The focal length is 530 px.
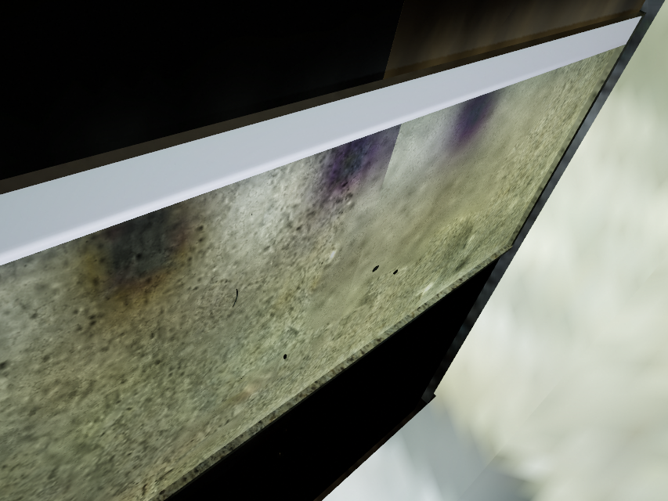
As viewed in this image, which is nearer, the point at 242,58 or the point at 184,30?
the point at 184,30

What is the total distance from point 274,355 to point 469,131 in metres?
0.456

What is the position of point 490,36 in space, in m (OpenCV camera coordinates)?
(0.200, -0.273, 0.671)

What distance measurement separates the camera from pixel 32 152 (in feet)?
1.132

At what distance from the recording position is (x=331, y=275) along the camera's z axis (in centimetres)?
78.1

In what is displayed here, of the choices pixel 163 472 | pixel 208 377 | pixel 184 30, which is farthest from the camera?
pixel 163 472

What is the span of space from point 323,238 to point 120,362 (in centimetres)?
28.2

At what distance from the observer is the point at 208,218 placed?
511 mm

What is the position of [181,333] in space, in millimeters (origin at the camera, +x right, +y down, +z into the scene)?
(-171, 92, 597)

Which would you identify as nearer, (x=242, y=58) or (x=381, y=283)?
(x=242, y=58)

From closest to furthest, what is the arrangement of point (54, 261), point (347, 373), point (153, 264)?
point (54, 261)
point (153, 264)
point (347, 373)

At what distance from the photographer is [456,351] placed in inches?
72.37

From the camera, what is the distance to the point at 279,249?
2.082ft

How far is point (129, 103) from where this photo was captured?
0.372m

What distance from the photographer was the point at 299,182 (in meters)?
0.580

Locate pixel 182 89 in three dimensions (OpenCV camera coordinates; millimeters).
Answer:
(-112, -119, 396)

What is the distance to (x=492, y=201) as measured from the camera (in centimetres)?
112.0

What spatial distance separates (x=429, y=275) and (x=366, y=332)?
0.188 meters

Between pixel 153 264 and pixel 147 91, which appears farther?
pixel 153 264

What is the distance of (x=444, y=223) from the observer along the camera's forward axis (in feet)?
3.245

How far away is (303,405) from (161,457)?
34.6 centimetres

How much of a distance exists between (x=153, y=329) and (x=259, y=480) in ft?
2.370

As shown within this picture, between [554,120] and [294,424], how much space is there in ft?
2.683
